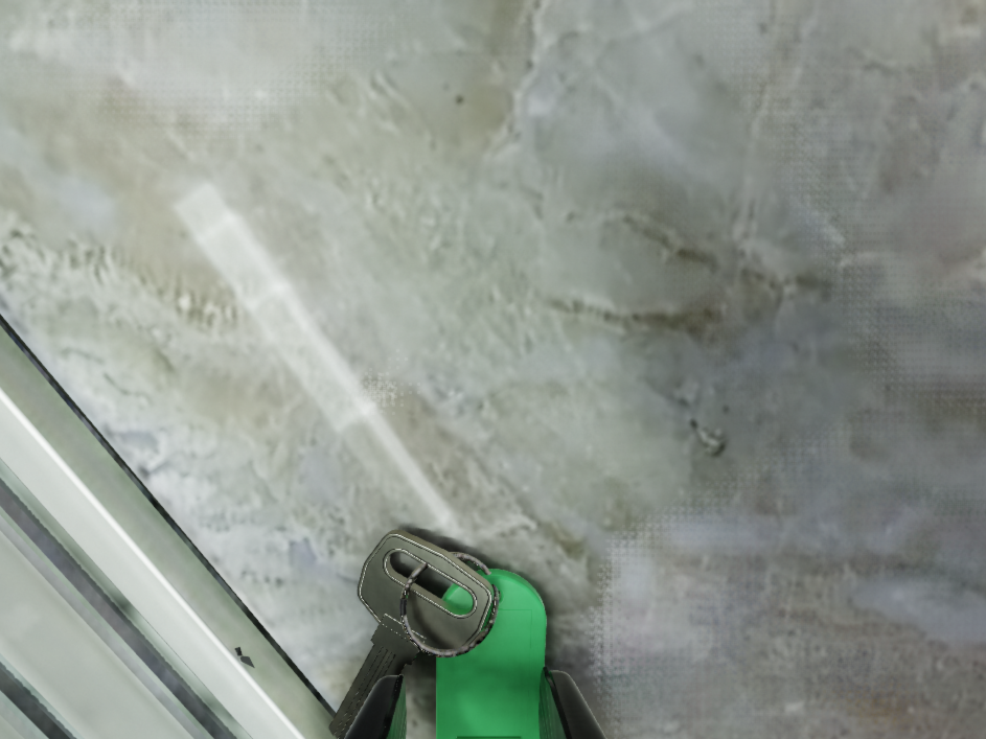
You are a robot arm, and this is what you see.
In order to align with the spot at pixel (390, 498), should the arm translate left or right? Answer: With the gripper as reference, the spot at pixel (390, 498) sits to the left.
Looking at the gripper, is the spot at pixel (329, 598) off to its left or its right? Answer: To center on the spot at pixel (329, 598), the arm must translate left.
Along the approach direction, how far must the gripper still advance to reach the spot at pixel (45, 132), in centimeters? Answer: Measured along the approach axis, the fingertips are short of the spot at pixel (45, 132) by 3.1 cm.
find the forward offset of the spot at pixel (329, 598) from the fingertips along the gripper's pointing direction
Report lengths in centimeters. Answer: To be level with the spot at pixel (329, 598), the gripper must still advance 1.4 cm.
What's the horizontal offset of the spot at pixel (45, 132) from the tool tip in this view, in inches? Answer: The lateral shift required before the jaws line up with the spot at pixel (45, 132) is 2.7 in to the left.
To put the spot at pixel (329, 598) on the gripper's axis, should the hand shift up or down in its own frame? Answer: In the end effector's frame, the vertical direction toward the spot at pixel (329, 598) is up.
